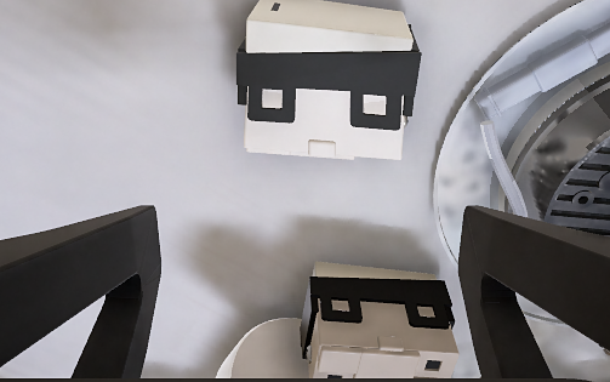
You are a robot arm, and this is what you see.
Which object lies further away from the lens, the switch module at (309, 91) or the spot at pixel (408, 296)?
spot at pixel (408, 296)
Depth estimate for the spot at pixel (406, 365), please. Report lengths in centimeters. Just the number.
18.2
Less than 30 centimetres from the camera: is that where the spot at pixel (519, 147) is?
yes
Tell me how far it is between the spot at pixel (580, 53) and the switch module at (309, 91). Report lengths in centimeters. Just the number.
7.0
